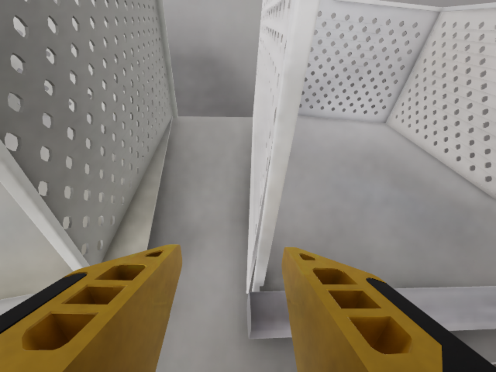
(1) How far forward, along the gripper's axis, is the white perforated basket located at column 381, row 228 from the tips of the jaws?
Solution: 83 mm.
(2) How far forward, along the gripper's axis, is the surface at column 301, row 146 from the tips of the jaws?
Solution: 250 mm.
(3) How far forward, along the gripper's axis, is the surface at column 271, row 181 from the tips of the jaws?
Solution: 9 mm.
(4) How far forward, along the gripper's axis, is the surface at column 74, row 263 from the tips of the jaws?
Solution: 24 mm.
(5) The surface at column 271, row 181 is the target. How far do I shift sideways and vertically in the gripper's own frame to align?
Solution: 18 mm right; 34 mm up.
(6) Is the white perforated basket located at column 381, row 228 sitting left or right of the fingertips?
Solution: Right.
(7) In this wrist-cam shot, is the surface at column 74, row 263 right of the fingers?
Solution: No.
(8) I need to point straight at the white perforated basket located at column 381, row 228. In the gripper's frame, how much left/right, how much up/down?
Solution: 140 mm right; 54 mm down.
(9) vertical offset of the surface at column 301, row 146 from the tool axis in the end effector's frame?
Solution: 20 mm down.
